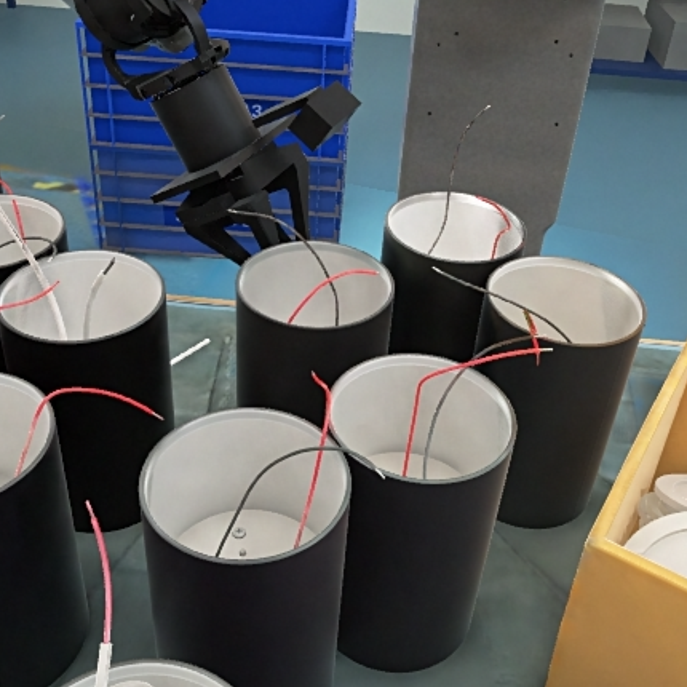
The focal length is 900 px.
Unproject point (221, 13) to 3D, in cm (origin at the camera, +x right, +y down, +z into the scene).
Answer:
(-32.9, -88.8, 235.5)

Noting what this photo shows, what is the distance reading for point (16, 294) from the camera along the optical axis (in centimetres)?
53.0

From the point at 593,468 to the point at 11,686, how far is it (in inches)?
14.16

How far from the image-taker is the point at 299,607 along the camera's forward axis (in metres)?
0.404

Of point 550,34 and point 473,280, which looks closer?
point 473,280

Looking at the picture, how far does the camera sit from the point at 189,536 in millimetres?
473

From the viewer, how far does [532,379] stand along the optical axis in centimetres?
52.2

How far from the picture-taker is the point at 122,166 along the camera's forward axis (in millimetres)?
2187

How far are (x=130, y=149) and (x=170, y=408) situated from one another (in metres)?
1.709

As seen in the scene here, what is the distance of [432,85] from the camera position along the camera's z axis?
93.0 cm

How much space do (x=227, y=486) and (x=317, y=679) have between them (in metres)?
0.105

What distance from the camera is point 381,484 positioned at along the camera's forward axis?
1.380ft

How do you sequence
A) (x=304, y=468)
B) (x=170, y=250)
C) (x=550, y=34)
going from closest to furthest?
(x=304, y=468), (x=550, y=34), (x=170, y=250)

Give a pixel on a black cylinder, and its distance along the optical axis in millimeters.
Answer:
[238, 523], 482 millimeters

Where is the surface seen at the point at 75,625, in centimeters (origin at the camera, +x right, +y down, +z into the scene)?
(-14.4, 15.1, 49.3)

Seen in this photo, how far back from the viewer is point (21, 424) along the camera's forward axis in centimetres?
47.0

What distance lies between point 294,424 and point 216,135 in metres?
0.230

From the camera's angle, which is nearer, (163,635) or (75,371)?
(163,635)
